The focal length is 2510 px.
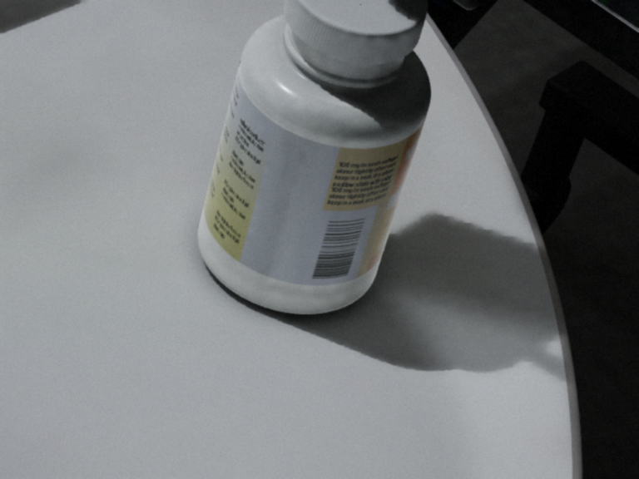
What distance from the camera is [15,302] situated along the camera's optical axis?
29.22 inches

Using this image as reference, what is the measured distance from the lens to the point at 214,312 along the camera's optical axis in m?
0.76

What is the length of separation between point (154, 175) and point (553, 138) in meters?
1.72

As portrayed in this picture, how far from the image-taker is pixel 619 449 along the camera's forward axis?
2.42m

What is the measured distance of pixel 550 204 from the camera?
2.56m

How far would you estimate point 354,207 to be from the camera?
0.74 meters

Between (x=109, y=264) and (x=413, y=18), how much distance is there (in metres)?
0.12

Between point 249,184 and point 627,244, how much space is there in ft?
6.43

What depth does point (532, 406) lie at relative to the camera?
2.487 ft

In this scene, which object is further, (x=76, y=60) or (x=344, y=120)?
(x=76, y=60)

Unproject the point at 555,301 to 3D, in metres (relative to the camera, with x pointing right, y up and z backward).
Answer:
(0.075, -0.020, -0.798)

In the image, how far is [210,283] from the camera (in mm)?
768

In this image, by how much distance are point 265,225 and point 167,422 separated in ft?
0.22

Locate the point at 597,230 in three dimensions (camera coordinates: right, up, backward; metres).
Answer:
(0.296, 0.009, -2.671)

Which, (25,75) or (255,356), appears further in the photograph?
(25,75)

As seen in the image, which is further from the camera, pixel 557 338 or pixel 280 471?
pixel 557 338

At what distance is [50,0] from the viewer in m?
0.86
